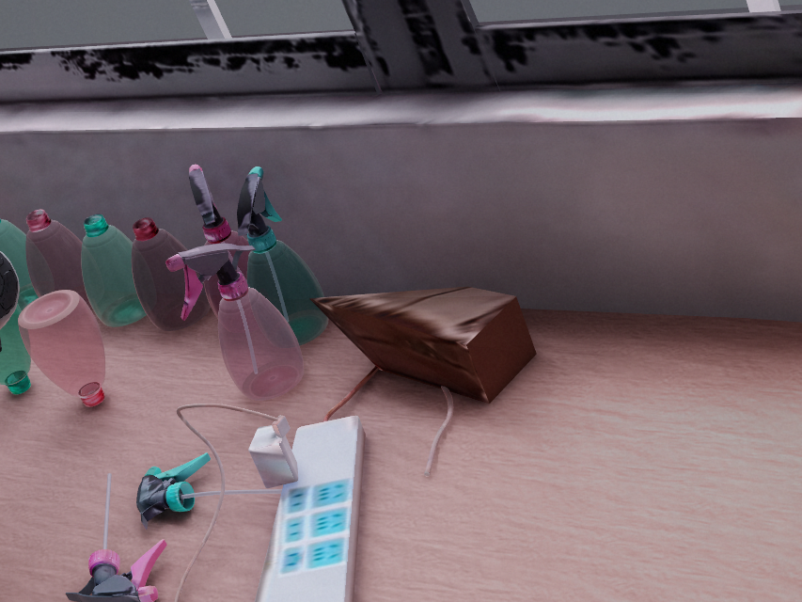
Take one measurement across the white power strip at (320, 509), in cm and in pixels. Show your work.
Real size ≈ 8.1 cm
Endpoints: (278, 506), (359, 512)
Size in pixels = √((359 − 278)² + (512 − 506)²) = 81 px
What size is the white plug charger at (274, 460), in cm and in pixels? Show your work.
Real size ≈ 6.0 cm
Endpoints: (266, 426), (280, 485)
Size in pixels = √((280 − 266)² + (485 − 426)²) = 61 px
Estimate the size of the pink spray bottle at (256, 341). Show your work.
Real size ≈ 12.3 cm
Endpoints: (238, 296), (279, 396)
Size in pixels = √((279 − 238)² + (396 − 296)²) = 108 px
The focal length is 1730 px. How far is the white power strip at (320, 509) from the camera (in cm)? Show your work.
Distance = focal length × real size / size in pixels = 1730 × 8.1 / 81 = 173.0 cm
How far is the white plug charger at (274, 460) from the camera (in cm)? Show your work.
Distance = focal length × real size / size in pixels = 1730 × 6.0 / 61 = 170.2 cm
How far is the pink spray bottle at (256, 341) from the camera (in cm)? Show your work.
Distance = focal length × real size / size in pixels = 1730 × 12.3 / 108 = 197.0 cm
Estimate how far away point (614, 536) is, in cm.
156.0
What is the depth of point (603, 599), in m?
1.499
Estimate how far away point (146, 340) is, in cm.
207.4
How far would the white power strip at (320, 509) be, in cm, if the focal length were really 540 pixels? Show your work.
Distance = focal length × real size / size in pixels = 540 × 8.1 / 81 = 54.0 cm
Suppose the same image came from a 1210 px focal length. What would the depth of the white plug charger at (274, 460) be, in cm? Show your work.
Distance = focal length × real size / size in pixels = 1210 × 6.0 / 61 = 119.0 cm
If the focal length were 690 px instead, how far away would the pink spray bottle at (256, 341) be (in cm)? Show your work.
Distance = focal length × real size / size in pixels = 690 × 12.3 / 108 = 78.6 cm
